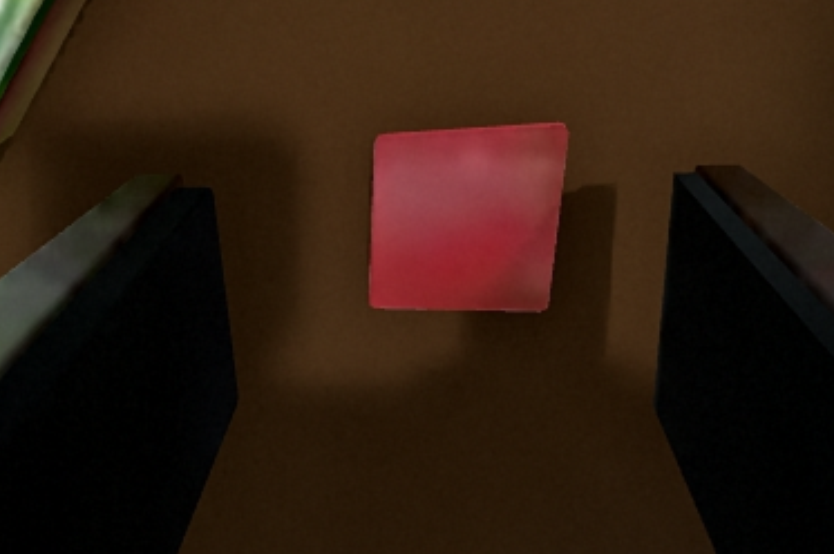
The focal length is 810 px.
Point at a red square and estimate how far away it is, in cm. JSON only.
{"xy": [477, 193], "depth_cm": 9.5}
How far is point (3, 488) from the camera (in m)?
0.037
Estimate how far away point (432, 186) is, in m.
0.095
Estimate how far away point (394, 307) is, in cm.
10.0
